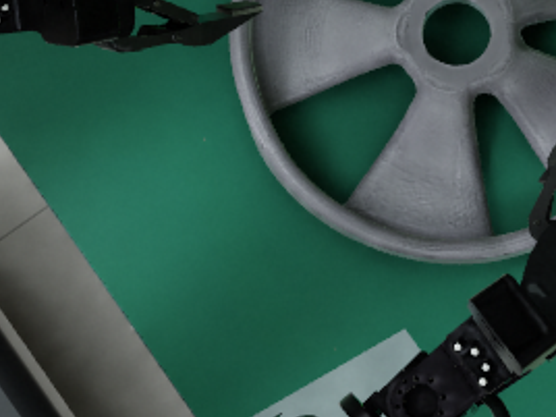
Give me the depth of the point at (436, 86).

The estimated depth of the point at (436, 86) from the camera is 2.59 m.

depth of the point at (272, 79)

Looking through the camera, the point at (272, 79) is about 2.63 m away.

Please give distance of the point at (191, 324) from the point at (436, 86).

From the point at (191, 324) to the point at (436, 86) it is 0.22 m.

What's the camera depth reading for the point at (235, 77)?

Seen from the camera, the point at (235, 77) lies at a depth of 2.61 m.

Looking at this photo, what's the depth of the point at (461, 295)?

Measured from the camera, the point at (461, 295) is 2.62 m away.

